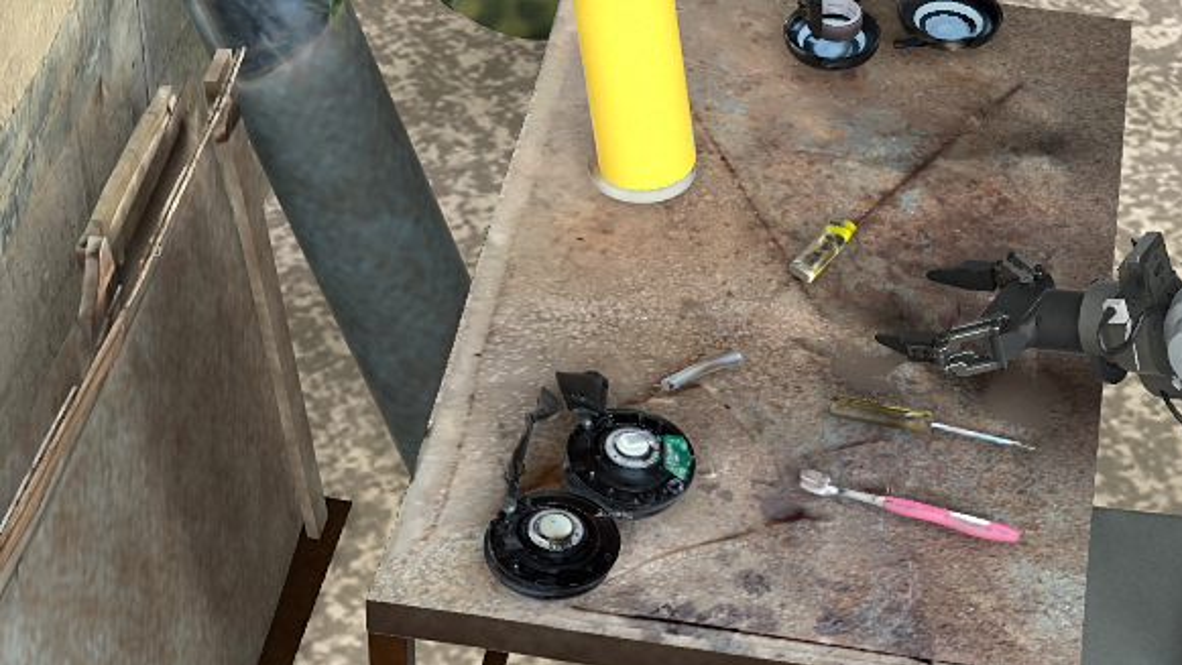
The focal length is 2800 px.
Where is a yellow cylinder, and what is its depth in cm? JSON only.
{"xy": [623, 41], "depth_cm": 247.3}
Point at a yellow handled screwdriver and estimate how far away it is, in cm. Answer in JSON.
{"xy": [851, 409], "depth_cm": 243.0}
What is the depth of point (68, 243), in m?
2.975
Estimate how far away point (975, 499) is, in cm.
239.0
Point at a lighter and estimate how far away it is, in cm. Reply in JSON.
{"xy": [841, 230], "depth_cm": 258.5}
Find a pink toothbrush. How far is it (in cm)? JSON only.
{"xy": [977, 527], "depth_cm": 234.8}
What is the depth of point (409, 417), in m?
3.377
